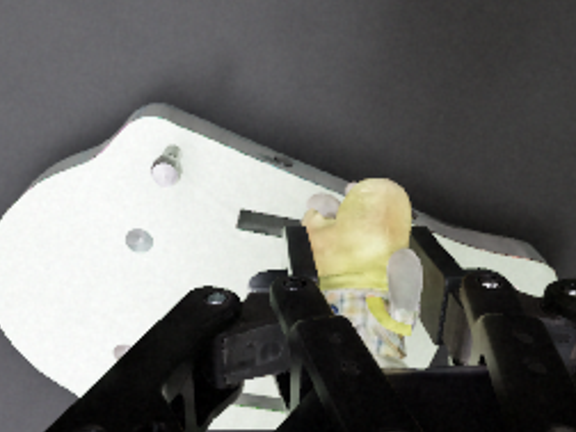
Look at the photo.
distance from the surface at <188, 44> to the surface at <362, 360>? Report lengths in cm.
17.4 cm

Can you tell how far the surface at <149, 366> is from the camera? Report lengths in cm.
9.6 cm

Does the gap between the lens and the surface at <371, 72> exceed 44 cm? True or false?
false

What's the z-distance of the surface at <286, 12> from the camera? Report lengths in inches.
8.8 in

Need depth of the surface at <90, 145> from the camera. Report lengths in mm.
242 mm

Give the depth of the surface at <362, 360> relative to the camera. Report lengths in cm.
9.2 cm

